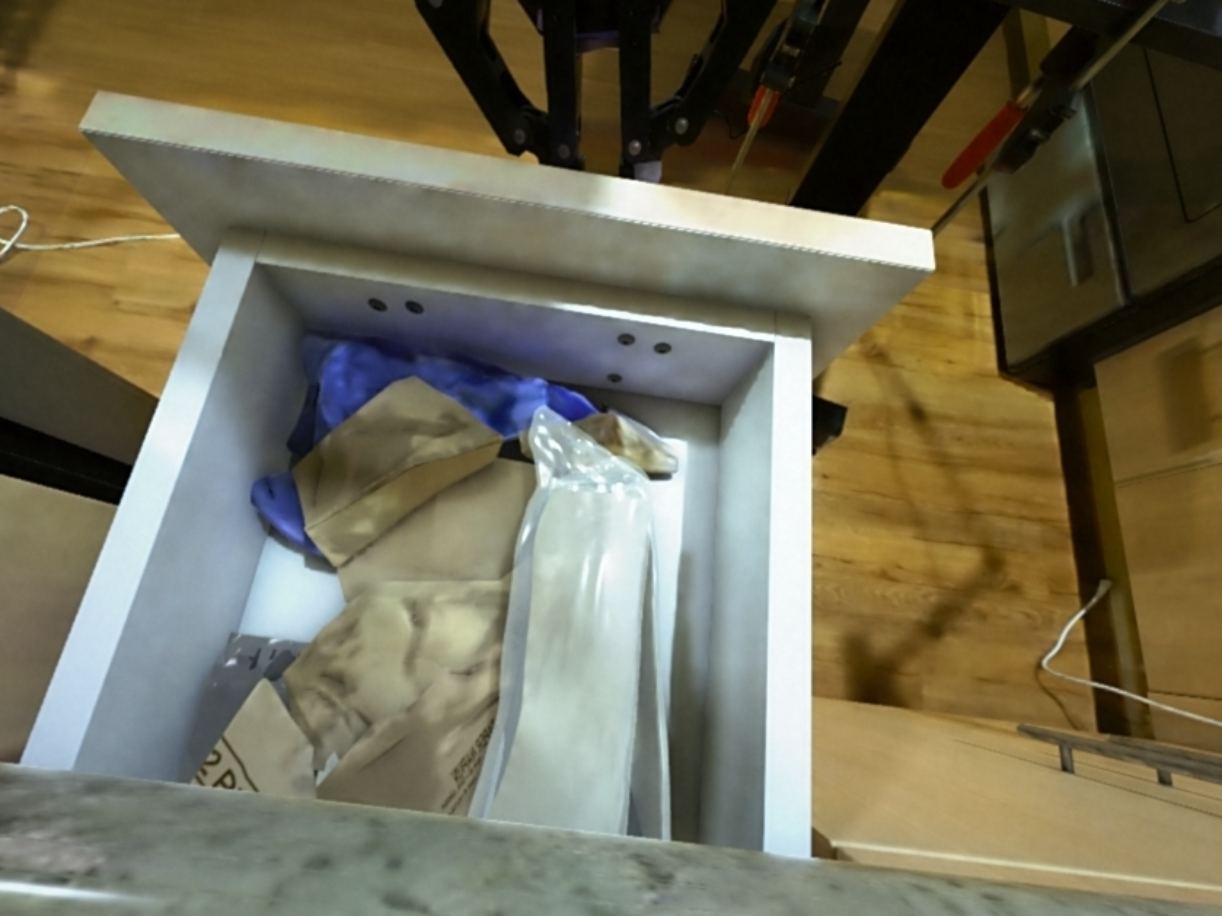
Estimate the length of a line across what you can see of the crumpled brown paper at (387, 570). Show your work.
Physical size ≈ 11.1 cm
Edges: (300, 461), (462, 665)
Size in pixels = √((462 - 300)² + (665 - 461)²) = 260 px
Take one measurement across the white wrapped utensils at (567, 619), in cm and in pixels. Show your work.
Physical size ≈ 5.3 cm
Edges: (508, 611), (640, 630)
Size in pixels = √((640 - 508)² + (630 - 611)²) = 133 px
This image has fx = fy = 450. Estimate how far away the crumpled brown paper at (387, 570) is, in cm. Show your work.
Depth = focal length · physical size / size in pixels = 450 · 11.1 / 260 = 19.2 cm
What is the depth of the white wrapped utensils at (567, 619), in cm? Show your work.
Depth = focal length · physical size / size in pixels = 450 · 5.3 / 133 = 17.9 cm
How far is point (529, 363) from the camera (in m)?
0.23
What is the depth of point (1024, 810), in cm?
26.0
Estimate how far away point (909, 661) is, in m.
0.94
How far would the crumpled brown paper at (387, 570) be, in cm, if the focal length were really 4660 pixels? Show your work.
Depth = focal length · physical size / size in pixels = 4660 · 11.1 / 260 = 198.9 cm
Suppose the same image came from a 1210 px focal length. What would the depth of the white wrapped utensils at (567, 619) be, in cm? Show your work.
Depth = focal length · physical size / size in pixels = 1210 · 5.3 / 133 = 48.2 cm
